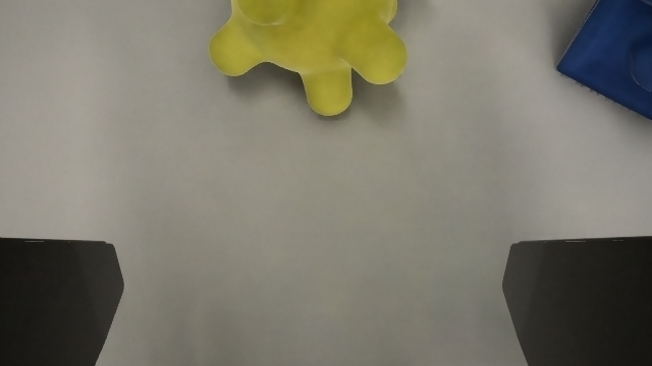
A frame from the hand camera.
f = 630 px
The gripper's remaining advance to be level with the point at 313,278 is 51 mm.
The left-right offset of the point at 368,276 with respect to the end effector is 16 mm right.
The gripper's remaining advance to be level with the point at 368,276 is 51 mm.
